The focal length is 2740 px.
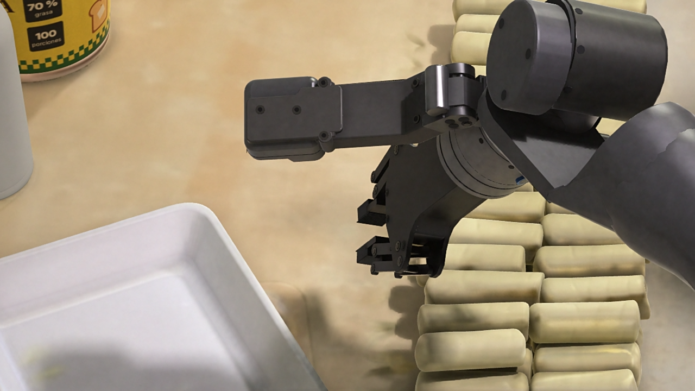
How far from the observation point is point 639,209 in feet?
4.414

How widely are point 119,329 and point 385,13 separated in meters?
0.369

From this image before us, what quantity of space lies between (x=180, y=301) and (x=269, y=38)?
0.282 m

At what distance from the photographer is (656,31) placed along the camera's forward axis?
140.4 cm

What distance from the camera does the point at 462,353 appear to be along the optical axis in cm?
161.6

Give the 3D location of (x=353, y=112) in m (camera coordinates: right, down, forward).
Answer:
(0.003, -0.044, 1.464)

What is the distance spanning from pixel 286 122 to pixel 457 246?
0.253 meters

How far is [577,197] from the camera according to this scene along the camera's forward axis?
54.37 inches

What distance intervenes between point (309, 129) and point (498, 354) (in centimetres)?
23.0

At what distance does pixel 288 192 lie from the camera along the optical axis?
1.806 m

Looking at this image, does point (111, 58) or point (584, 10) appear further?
point (111, 58)

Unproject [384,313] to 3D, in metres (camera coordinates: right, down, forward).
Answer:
(0.023, 0.073, 1.712)

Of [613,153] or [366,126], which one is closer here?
[613,153]

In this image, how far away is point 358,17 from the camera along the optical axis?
1953 mm

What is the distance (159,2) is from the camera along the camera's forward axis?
1976mm

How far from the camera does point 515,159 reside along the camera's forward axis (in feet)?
4.625

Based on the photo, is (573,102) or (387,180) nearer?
(573,102)

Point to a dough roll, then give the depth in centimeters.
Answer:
(605,323), 163.5 centimeters
